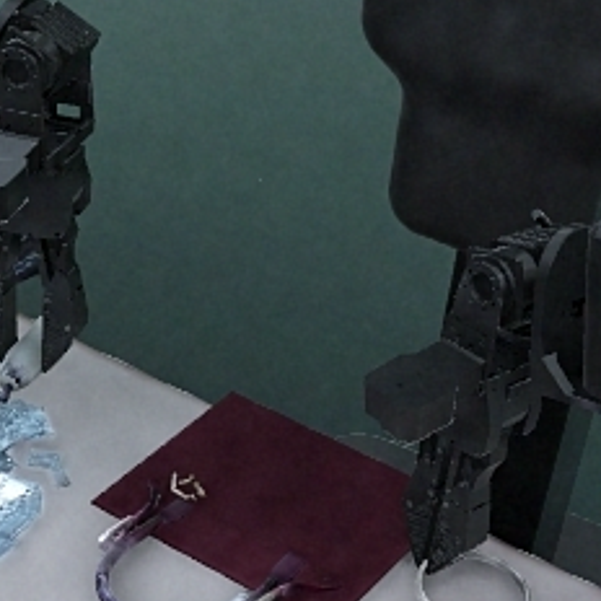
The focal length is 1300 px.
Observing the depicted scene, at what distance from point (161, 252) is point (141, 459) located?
6.043 feet

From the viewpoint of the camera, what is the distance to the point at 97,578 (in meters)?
0.91

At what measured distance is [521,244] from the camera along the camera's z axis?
2.764ft

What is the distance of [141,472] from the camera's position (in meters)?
1.04

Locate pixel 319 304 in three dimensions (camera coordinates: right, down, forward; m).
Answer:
(0.041, 0.009, 2.763)

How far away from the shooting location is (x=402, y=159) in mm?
1079

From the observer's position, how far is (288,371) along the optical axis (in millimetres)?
2531

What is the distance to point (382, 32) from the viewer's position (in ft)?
3.30

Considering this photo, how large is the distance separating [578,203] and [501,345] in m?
0.18

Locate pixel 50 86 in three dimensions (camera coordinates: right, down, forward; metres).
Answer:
(-0.178, -0.152, 0.939)

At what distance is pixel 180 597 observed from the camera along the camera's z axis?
0.93 m

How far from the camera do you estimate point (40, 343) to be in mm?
1071

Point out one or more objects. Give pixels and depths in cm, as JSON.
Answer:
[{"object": "dark red bag panel", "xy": [260, 516], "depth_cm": 101.3}]
